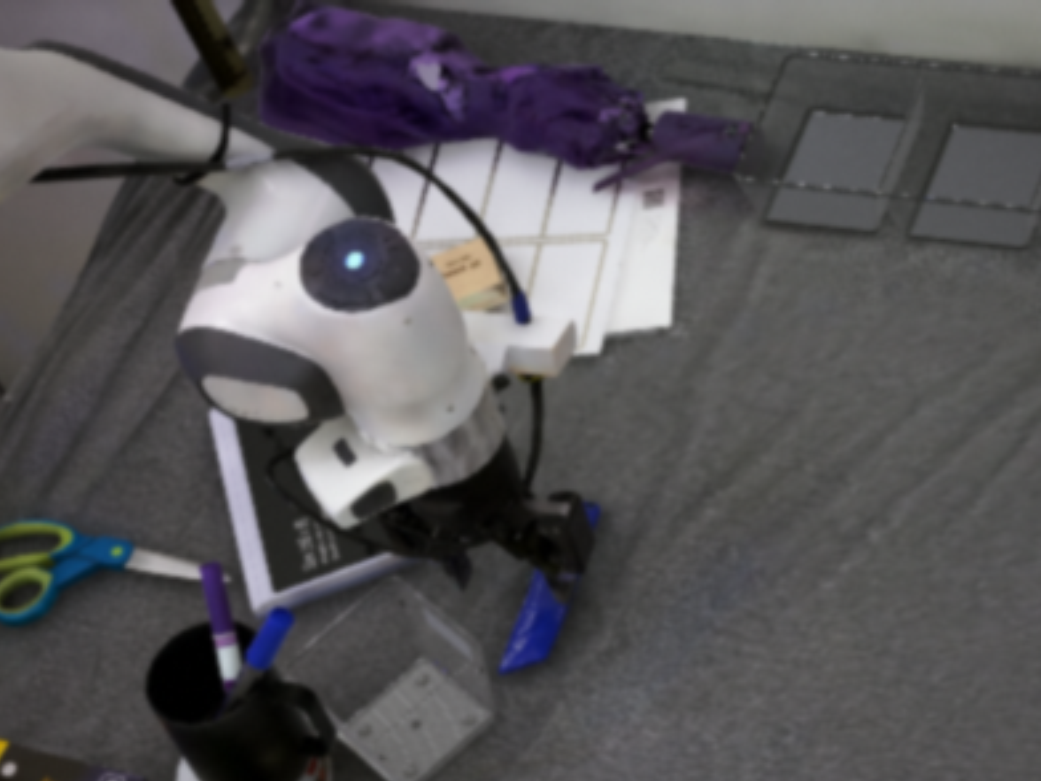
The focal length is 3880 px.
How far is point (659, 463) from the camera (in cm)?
265.4
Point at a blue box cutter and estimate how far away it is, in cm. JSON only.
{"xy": [540, 604], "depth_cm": 258.6}
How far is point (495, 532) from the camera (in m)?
2.472
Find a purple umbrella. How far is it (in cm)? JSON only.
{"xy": [423, 94], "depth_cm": 286.7}
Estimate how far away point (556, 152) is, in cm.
283.1
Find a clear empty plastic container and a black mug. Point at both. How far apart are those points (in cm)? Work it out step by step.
Clear empty plastic container: at (399, 646), depth ≈ 257.8 cm
Black mug: at (280, 731), depth ≈ 247.8 cm
Gap across the image ≈ 8.5 cm
Depth gap = 257.8 - 247.8 = 10.0 cm
Distance = √(gap across the image² + depth gap²) = √(8.5² + 10.0²) = 13.1 cm
